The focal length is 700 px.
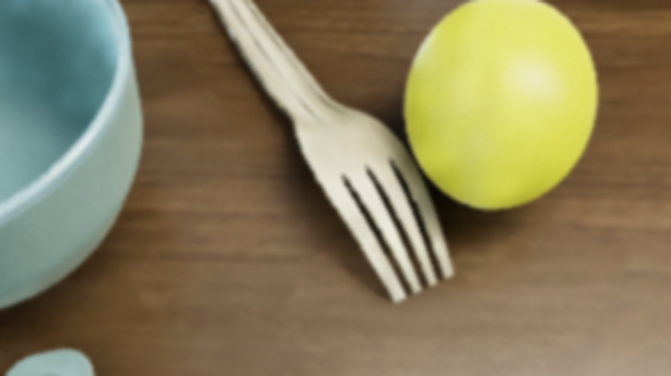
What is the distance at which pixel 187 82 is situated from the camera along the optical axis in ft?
0.70

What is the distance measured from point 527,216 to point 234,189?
0.258ft

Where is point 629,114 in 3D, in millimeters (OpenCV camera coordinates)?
(85, -22, 214)

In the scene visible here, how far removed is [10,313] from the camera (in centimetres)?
16.7

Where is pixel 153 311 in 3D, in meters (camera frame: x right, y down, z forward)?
(-0.045, 0.031, 0.170)

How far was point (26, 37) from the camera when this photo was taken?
0.18 metres

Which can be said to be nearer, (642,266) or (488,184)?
(488,184)

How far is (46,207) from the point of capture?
0.13 meters

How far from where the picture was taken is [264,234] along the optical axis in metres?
0.18

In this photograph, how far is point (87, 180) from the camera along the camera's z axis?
0.439 ft

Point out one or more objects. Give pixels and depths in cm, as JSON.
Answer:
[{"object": "lemon", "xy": [536, 105], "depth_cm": 16.1}, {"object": "large teal measuring cup", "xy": [17, 66], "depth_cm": 18.9}, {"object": "cream utensil", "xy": [338, 150], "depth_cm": 18.2}]

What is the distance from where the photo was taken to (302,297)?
17.4 centimetres

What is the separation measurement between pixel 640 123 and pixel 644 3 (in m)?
0.05

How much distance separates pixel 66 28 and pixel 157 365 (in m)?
0.09

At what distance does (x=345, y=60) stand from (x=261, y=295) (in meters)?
0.09

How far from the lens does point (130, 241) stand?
180mm

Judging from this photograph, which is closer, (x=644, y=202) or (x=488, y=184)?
(x=488, y=184)
